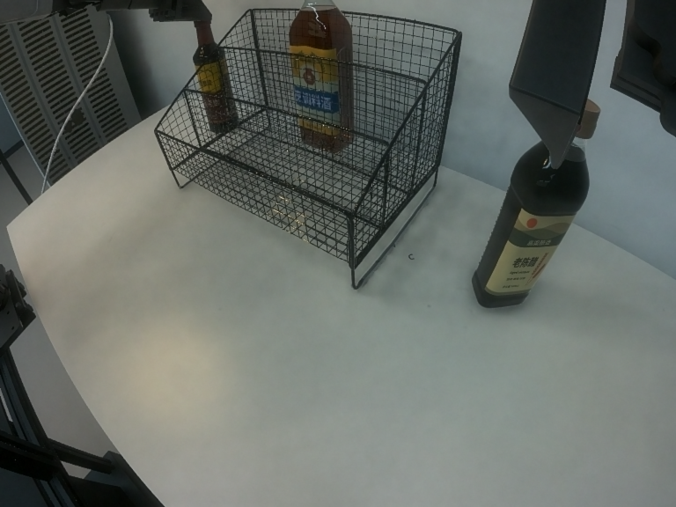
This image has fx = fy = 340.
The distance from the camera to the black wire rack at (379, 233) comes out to 0.385 metres.
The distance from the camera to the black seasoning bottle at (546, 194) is 0.229 metres.
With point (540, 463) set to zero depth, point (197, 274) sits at 0.166 metres.
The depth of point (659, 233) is 0.347 metres.
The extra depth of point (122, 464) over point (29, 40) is 0.197 metres.
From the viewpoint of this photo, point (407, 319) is 0.360 metres away.
